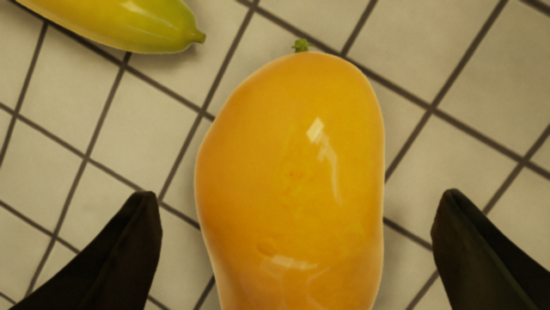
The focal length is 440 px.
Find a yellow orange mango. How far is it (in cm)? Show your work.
Location: (271, 204)
Edge pixels: (194, 174), (384, 174)
Span in pixels = 384 - 194 = 190 px
True span: about 6.0 cm
Depth = focal length * true span / span in pixels = 440 * 6.0 / 190 = 13.9 cm
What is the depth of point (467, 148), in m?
0.169
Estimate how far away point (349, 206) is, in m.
0.130
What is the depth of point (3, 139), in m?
0.212
